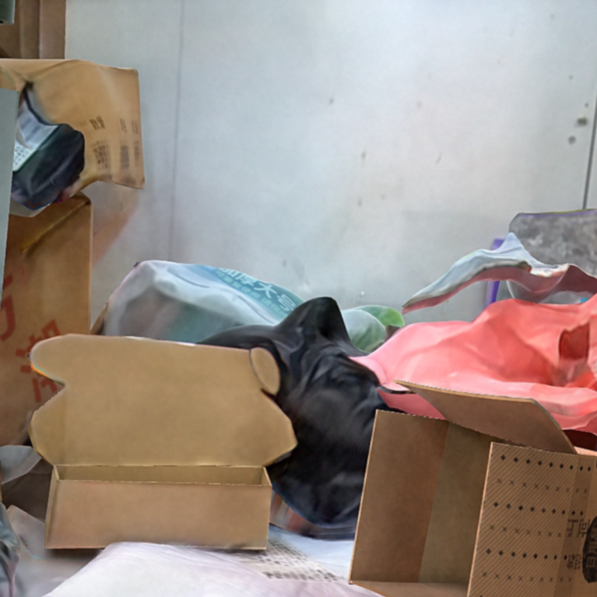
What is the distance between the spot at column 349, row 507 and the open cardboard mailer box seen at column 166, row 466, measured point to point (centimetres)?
Looks like 17.0 centimeters.

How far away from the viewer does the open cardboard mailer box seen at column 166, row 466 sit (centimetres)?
Its depth is about 81.0 centimeters.

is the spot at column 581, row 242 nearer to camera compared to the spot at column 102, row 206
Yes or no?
Yes.

